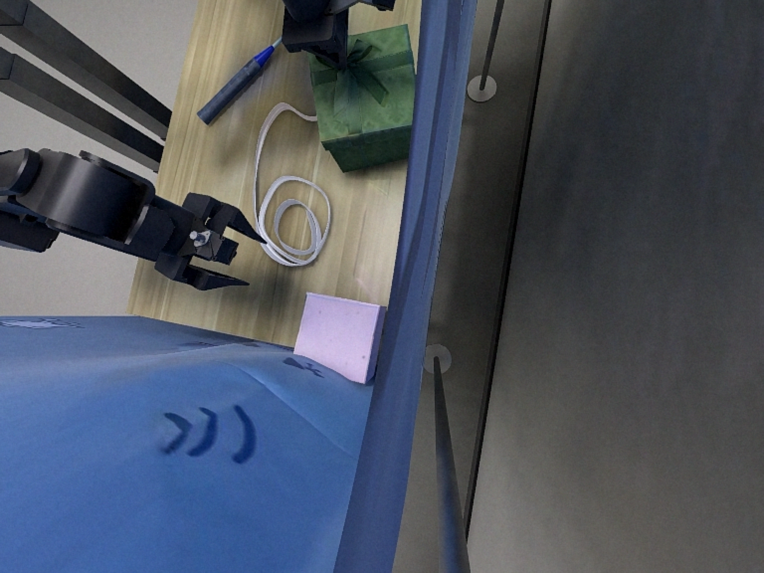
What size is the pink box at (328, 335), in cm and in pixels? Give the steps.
Real size ≈ 13.5 cm
Opposite edges: (298, 329), (379, 346)
Apparent size = √((379 − 298)² + (346 − 329)²) = 83 px
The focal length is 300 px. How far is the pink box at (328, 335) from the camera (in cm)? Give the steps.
Depth = focal length × real size ÷ apparent size = 300 × 13.5 ÷ 83 = 48.8 cm
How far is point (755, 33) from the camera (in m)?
0.289
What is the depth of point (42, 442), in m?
0.170
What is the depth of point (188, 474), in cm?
18.9
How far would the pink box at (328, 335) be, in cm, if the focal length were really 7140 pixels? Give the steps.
Depth = focal length × real size ÷ apparent size = 7140 × 13.5 ÷ 83 = 1161.3 cm
